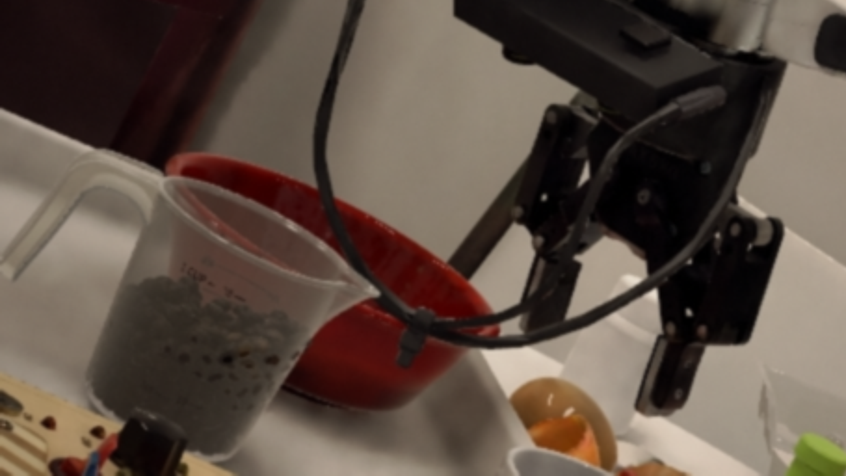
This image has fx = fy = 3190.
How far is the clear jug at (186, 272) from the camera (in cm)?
129.6
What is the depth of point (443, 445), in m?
1.404
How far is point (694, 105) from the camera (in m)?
1.276
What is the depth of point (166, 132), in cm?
251.9
